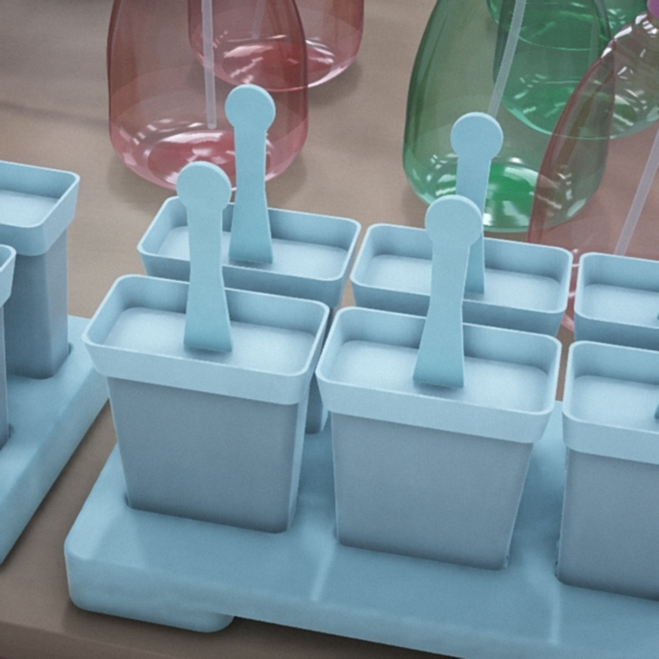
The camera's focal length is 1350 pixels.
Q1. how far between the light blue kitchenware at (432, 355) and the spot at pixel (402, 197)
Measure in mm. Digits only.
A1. 246

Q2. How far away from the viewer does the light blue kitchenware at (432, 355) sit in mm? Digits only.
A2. 354

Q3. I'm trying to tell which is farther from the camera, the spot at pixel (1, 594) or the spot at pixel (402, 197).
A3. spot at pixel (402, 197)

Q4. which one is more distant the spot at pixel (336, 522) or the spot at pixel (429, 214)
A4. spot at pixel (336, 522)

